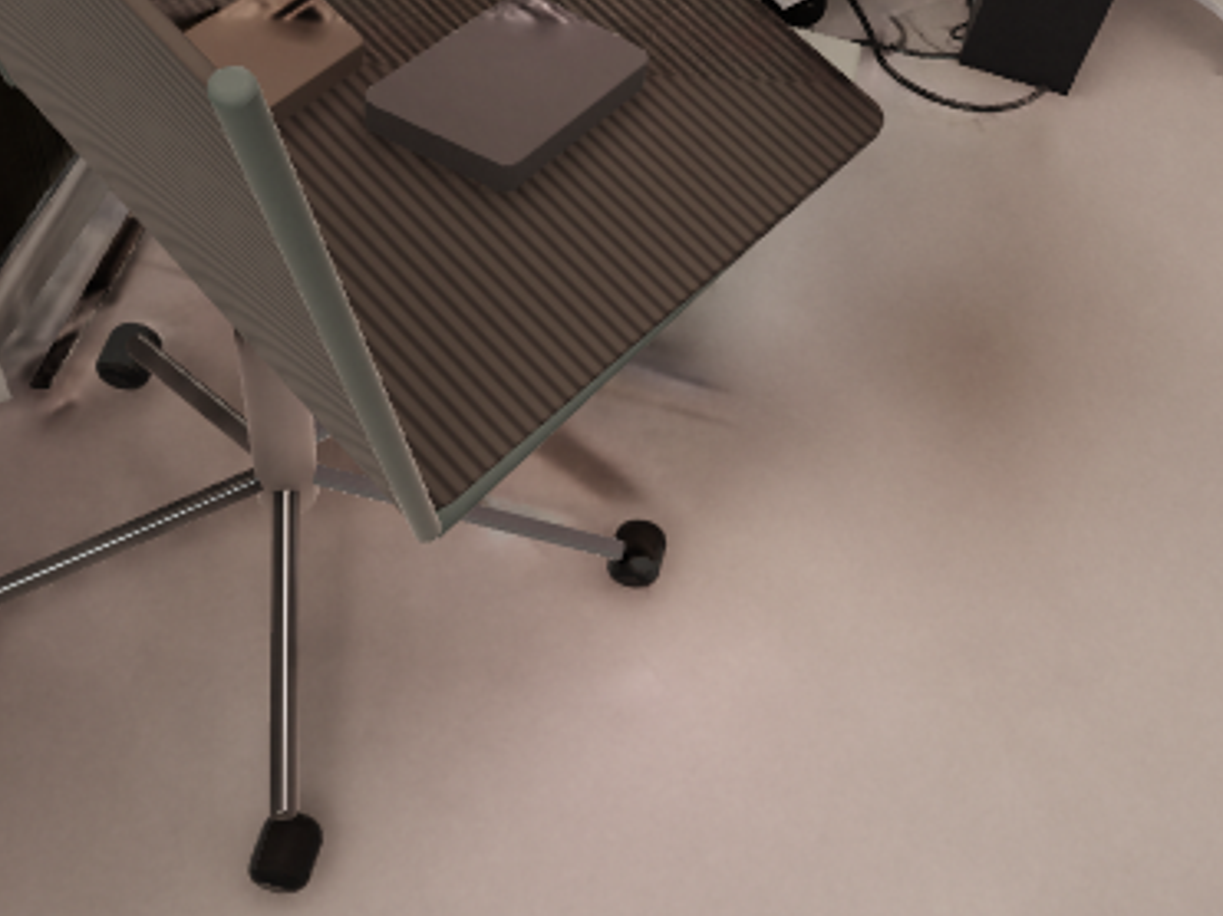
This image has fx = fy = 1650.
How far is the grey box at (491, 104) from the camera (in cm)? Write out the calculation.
Actual size: about 17.5 cm
Opposite edges: (419, 153), (604, 29)
Size in pixels = sqrt((604 - 419)^2 + (153 - 29)^2) = 223 px
Distance from the camera = focal length * actual size / size in pixels = 1650 * 17.5 / 223 = 129.5 cm
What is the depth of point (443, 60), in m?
1.218
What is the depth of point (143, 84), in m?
0.707
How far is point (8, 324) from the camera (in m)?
1.527
